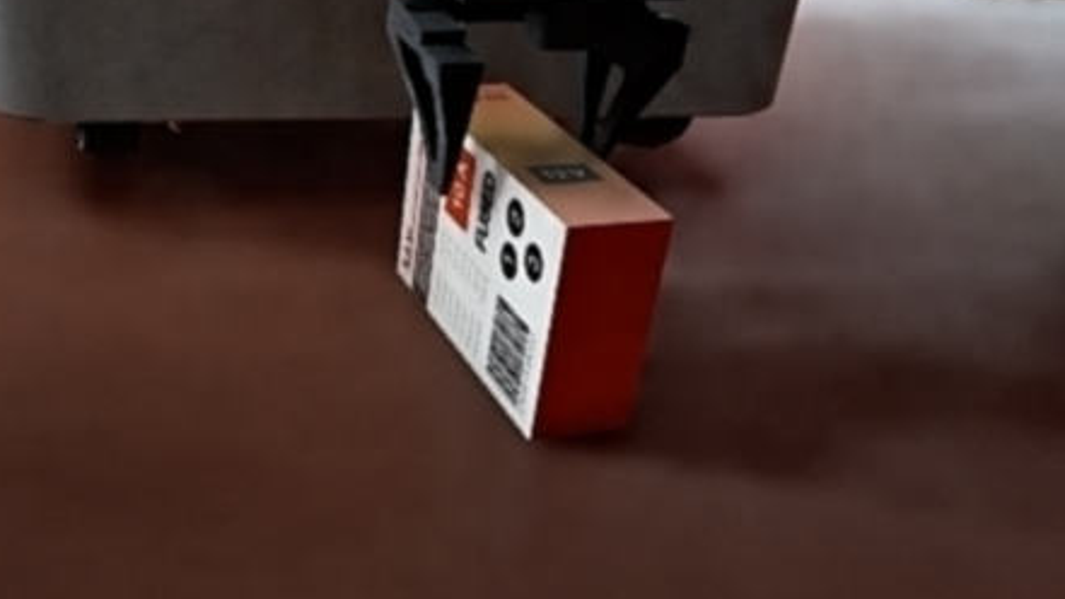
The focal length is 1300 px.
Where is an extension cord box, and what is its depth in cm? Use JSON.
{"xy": [575, 233], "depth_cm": 52.8}
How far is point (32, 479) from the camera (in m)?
0.53
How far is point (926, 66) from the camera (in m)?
1.14
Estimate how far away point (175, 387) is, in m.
0.59
